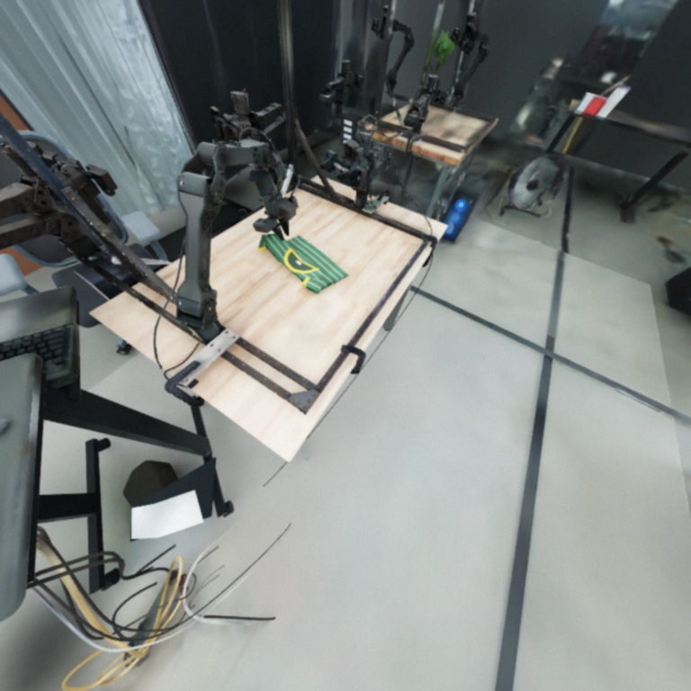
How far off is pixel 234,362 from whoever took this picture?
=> From the viewpoint of this photo, pixel 234,362 is 632 mm away.
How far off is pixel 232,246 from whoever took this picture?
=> From the viewpoint of this photo, pixel 232,246 is 911 mm away.
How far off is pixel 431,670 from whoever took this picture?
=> From the viewpoint of this photo, pixel 431,670 is 950 mm away.
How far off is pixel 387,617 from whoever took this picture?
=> From the viewpoint of this photo, pixel 387,617 is 1018 mm away.
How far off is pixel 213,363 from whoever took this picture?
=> From the viewpoint of this photo, pixel 213,363 is 645 mm away.
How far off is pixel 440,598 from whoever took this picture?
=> From the viewpoint of this photo, pixel 440,598 is 1063 mm away.
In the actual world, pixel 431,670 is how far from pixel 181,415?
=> Pixel 181,415 lies at a distance from pixel 431,670 of about 1703 mm.
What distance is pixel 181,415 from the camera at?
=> Along the camera's viewing axis, pixel 181,415 is 1388 mm out.
